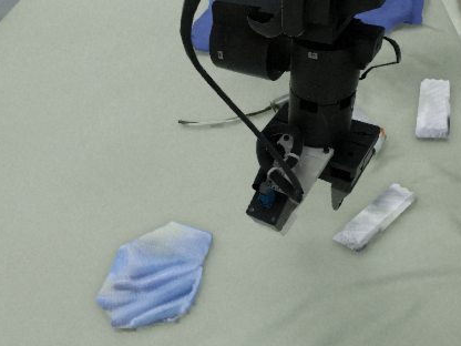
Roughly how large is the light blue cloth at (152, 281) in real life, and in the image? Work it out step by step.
True size ≈ 15.3 cm
Edges: (132, 328), (178, 222)
Size in the image = √((178 − 132)² + (328 − 222)²) = 116 px
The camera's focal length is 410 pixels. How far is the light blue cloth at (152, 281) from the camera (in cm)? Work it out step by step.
Distance = focal length × true size ÷ size in the image = 410 × 15.3 ÷ 116 = 54.1 cm
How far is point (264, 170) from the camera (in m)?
0.354
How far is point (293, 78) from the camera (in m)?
0.350
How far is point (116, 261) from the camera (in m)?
0.537
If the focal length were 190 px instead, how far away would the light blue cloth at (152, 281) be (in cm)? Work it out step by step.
Distance = focal length × true size ÷ size in the image = 190 × 15.3 ÷ 116 = 25.1 cm
